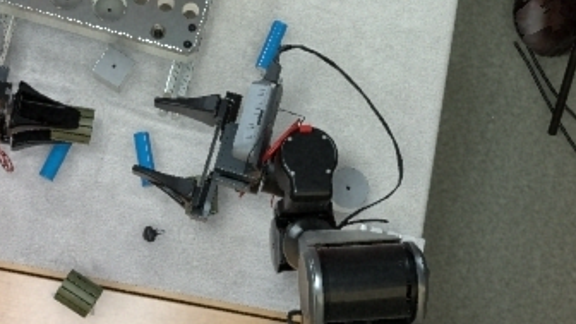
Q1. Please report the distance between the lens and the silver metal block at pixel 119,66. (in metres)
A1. 1.25

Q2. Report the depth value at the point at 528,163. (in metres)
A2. 2.12

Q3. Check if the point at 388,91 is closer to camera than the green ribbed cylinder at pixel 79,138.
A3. Nope

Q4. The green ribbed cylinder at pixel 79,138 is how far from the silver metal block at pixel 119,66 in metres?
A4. 0.15

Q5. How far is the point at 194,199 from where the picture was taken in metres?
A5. 1.12

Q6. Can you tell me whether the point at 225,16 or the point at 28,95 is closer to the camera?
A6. point at 28,95

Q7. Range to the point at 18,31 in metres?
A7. 1.27

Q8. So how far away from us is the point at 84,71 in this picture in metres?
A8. 1.28

